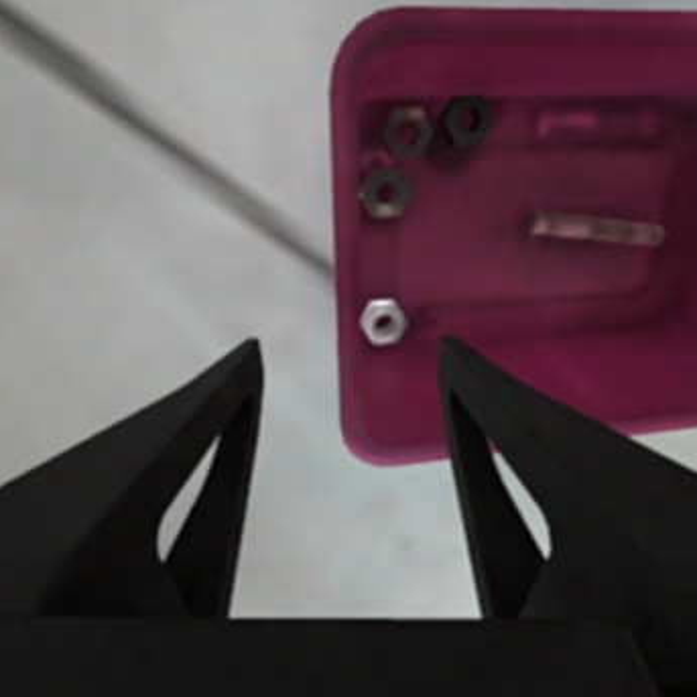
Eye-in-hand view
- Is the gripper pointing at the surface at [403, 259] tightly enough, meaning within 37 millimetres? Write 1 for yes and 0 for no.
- 1
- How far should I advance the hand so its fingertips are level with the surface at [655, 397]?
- 33 millimetres
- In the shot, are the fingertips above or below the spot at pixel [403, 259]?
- Below
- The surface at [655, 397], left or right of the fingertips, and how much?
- Right 120 millimetres
